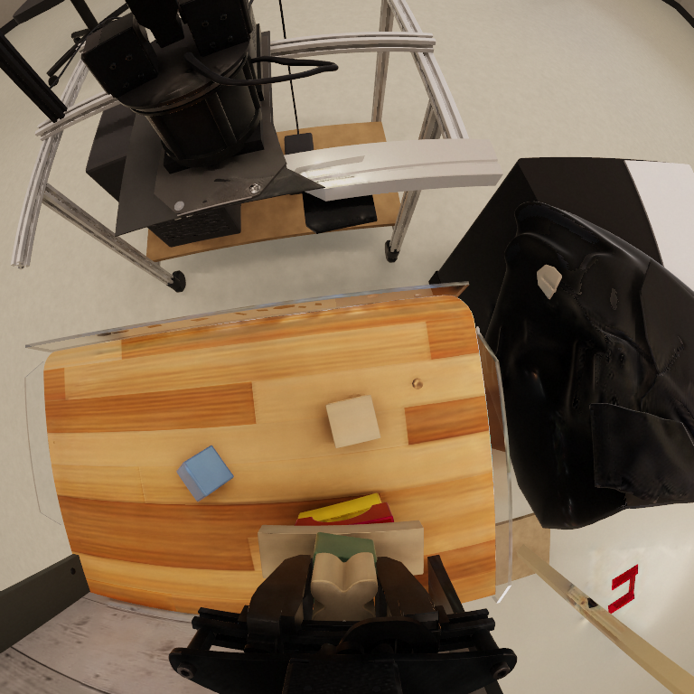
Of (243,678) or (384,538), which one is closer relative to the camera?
(243,678)

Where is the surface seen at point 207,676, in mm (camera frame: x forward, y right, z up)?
(65, -40, -95)

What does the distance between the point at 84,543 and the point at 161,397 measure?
17.7cm

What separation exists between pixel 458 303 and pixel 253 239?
50.8 cm

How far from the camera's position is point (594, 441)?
24.8 centimetres

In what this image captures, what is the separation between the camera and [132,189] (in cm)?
25.8

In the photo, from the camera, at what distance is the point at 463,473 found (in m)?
0.244

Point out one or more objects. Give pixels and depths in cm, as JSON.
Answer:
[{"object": "blue triangular block", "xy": [199, 471], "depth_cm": 22.9}, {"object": "natural wood cube", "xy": [348, 416], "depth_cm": 22.1}, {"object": "red arch block", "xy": [386, 516], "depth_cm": 18.4}]

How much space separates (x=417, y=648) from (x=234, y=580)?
0.217 meters

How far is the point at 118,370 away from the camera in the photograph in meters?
0.254

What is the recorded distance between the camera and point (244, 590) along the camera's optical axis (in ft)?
0.757

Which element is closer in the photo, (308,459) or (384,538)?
(384,538)

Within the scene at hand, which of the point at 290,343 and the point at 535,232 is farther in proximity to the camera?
the point at 535,232

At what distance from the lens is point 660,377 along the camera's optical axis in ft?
0.774

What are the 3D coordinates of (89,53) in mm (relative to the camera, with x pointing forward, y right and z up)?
(120, -156, 178)

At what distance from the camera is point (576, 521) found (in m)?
0.371

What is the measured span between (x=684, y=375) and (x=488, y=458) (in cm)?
24.6

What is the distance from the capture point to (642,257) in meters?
0.296
